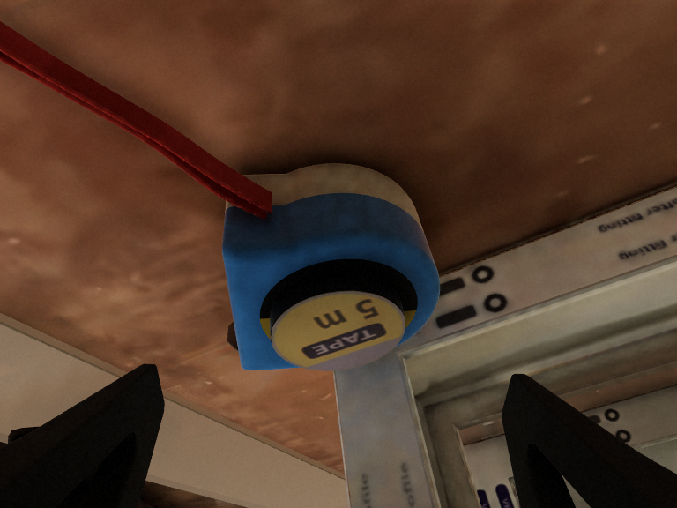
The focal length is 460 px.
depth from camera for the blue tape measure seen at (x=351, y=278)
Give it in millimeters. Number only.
117
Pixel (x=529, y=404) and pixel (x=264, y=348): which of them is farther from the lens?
pixel (x=264, y=348)
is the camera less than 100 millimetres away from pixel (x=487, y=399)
No
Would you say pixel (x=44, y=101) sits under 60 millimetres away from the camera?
No
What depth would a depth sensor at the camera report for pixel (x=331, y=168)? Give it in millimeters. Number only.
131
